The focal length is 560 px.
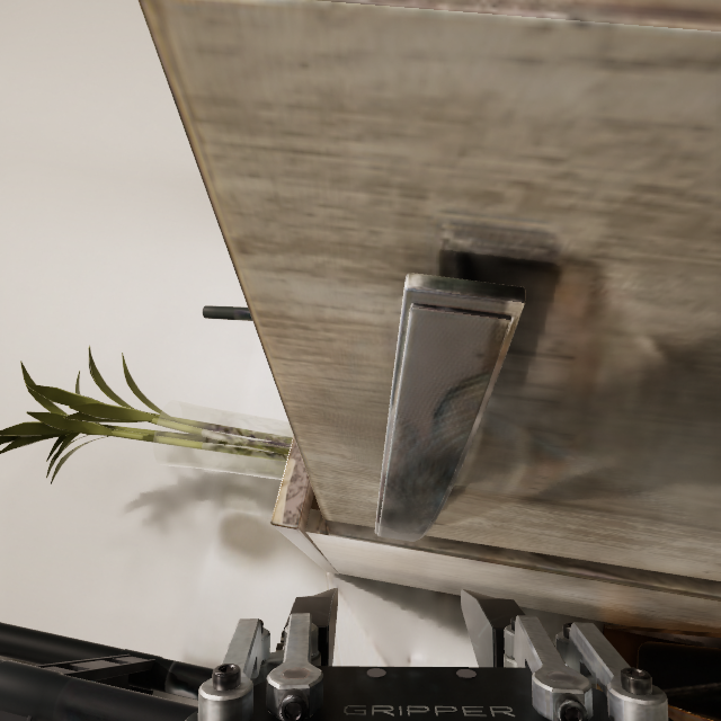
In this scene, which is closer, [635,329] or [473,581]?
[635,329]

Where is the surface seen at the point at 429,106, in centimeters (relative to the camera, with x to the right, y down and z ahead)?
(1.0, -3.7, 8.2)

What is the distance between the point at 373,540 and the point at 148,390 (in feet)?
1.914

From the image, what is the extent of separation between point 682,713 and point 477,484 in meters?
0.435

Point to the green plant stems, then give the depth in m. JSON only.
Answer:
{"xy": [28, 430], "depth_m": 0.662}

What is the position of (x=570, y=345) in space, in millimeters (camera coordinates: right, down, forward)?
(50, -4, 133)

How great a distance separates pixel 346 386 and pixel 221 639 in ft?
2.134

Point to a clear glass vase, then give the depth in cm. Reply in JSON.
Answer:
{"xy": [256, 455], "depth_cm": 64.5}

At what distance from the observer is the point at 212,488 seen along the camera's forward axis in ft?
2.553

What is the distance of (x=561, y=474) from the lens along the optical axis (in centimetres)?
21.5

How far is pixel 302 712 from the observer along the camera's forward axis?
0.102 metres

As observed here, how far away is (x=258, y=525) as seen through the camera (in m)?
0.757

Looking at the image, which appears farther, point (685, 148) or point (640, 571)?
point (640, 571)

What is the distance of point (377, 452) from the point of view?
0.740ft

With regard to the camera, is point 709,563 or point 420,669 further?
point 709,563

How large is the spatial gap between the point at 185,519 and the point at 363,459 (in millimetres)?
603

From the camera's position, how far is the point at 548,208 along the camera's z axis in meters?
0.096

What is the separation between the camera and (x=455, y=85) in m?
0.078

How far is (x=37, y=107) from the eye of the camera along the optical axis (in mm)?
1082
